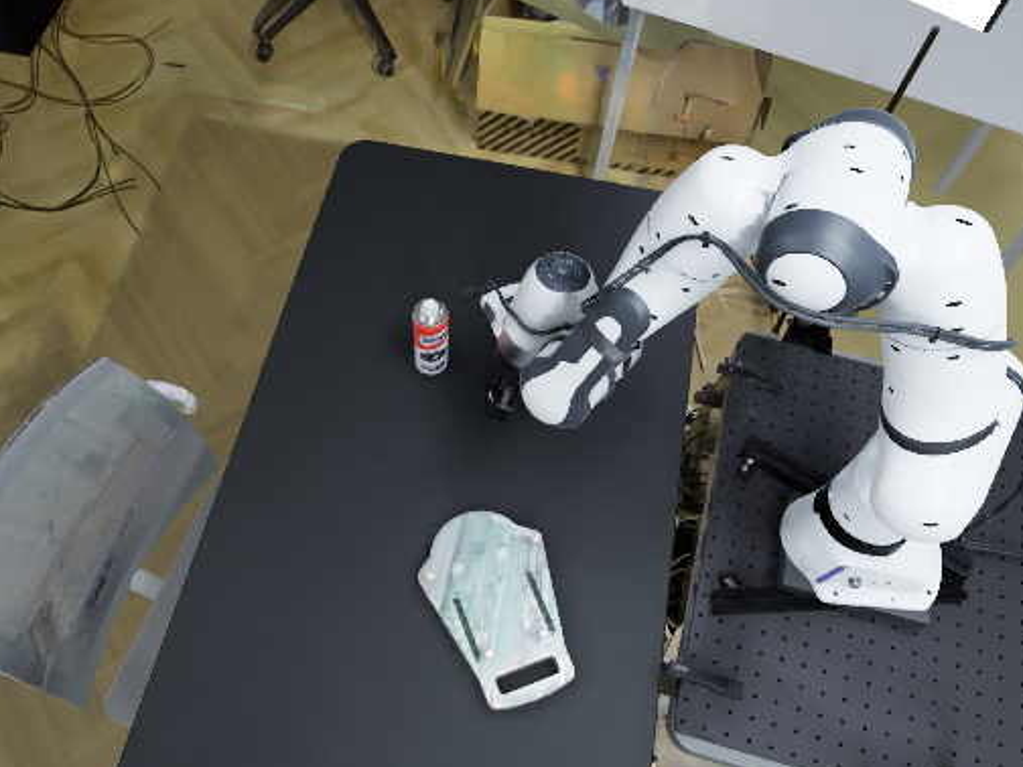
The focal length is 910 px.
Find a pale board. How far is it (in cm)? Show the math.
Pixel: (488, 611)
Edge pixels: (468, 513), (516, 707)
Span in the image = sqrt((516 - 468)^2 + (707 - 513)^2) = 200 px
True span ≈ 28.1 cm
Distance = focal length * true span / span in the image = 910 * 28.1 / 200 = 127.9 cm
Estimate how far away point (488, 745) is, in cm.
120.4
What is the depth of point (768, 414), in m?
1.44
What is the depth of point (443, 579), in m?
1.29
